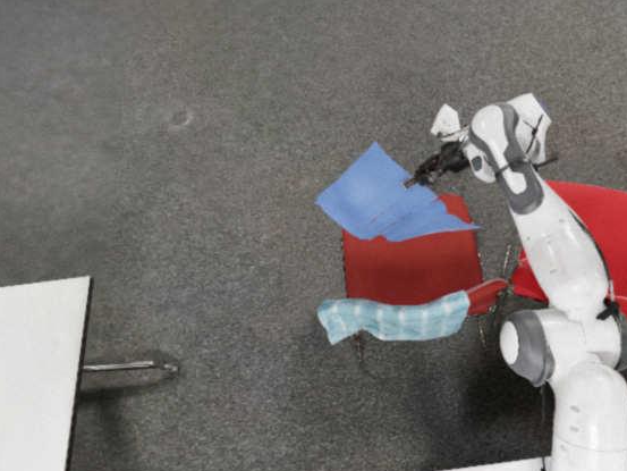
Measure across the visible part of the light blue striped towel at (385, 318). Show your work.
Real size: about 37.7 cm
Edge pixels: (322, 323), (467, 313)
Apparent size = sqrt((467 - 322)^2 + (323 - 313)^2) = 145 px
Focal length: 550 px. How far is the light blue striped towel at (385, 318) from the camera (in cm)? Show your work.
Distance from the camera = focal length * real size / apparent size = 550 * 37.7 / 145 = 143.0 cm
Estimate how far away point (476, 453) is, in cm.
193.3
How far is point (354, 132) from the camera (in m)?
2.59
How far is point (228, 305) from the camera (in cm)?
227.9
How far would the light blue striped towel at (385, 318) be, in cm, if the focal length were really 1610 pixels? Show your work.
Distance from the camera = focal length * real size / apparent size = 1610 * 37.7 / 145 = 418.6 cm
